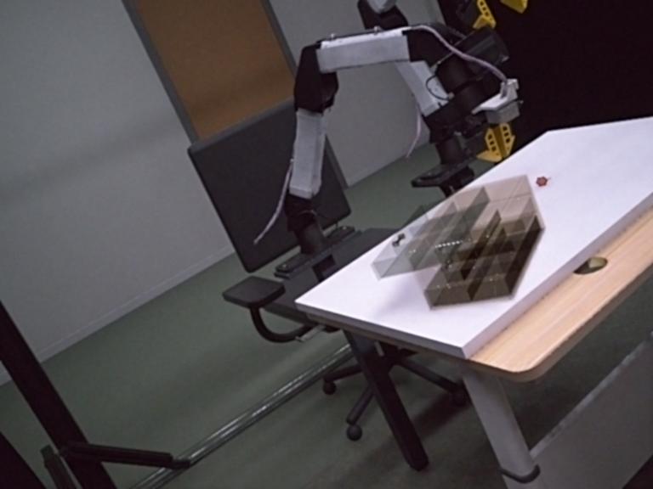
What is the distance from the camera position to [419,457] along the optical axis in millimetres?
1603

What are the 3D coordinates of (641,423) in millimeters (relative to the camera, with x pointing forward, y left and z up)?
(1063, -526, -299)

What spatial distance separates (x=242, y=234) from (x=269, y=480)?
74.0 centimetres

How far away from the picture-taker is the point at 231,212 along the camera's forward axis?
1990 mm

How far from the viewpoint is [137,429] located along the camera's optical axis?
2.514 meters

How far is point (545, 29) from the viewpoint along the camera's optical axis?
2.643 meters

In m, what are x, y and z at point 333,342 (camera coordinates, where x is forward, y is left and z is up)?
(2.514, -0.029, -0.388)

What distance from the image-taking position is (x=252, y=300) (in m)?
1.557

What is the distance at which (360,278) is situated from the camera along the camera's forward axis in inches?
47.97

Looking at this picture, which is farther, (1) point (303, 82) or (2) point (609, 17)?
(2) point (609, 17)

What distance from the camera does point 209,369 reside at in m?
2.776

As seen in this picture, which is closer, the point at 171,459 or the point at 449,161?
the point at 449,161

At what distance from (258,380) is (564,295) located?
176.6cm

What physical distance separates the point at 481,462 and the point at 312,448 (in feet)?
1.810

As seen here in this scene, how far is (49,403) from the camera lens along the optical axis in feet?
6.167

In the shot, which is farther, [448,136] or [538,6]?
[538,6]

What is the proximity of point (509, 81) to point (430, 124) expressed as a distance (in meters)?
0.493
